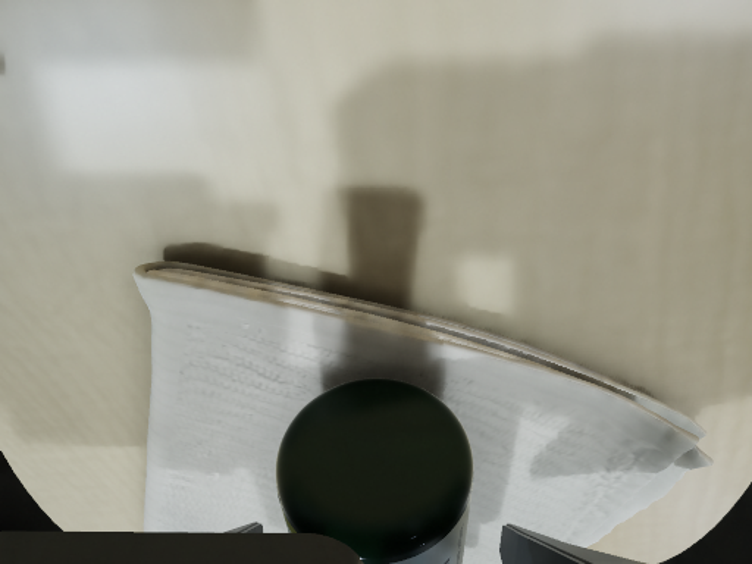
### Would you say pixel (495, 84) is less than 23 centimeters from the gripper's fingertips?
yes

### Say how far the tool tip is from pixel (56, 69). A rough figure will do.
I'd put it at 15 centimeters.

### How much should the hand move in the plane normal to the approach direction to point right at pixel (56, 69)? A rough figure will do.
Move the gripper 7 centimeters left and 13 centimeters up.

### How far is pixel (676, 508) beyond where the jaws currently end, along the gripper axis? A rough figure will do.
About 5 centimeters, forward only.

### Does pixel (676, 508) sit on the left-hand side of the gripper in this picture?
no

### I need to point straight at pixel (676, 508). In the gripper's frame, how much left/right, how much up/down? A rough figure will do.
It's 13 centimeters right and 4 centimeters down.

